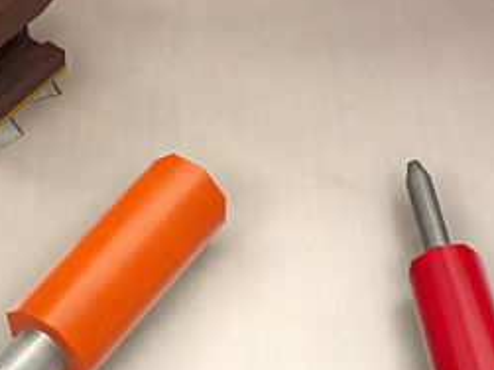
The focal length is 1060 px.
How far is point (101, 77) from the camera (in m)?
0.236
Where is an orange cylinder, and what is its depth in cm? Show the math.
Pixel: (63, 319)
Opposite edges: (35, 281), (110, 353)
Size in pixels = √((110 - 35)² + (353 - 281)²) = 104 px
Actual size ≈ 1.8 cm
Distance = focal length × actual size / size in pixels = 1060 × 1.8 / 104 = 18.3 cm
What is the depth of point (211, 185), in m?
0.197
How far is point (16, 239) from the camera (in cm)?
21.0
